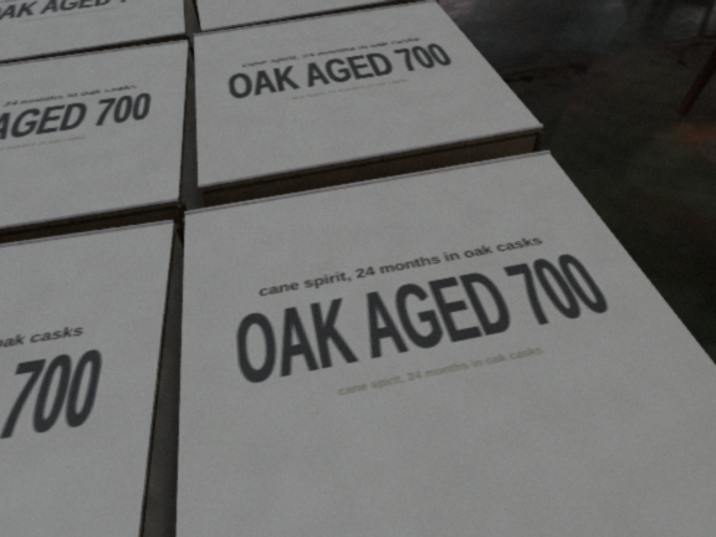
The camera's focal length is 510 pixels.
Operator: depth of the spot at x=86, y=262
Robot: 0.123 m
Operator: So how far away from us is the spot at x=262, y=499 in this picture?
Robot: 0.085 m
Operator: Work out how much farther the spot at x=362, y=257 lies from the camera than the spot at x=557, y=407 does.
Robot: 0.027 m
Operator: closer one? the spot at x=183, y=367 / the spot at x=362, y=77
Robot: the spot at x=183, y=367
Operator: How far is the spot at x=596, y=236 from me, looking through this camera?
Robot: 0.121 m
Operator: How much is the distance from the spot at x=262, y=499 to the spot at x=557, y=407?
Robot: 0.054 m
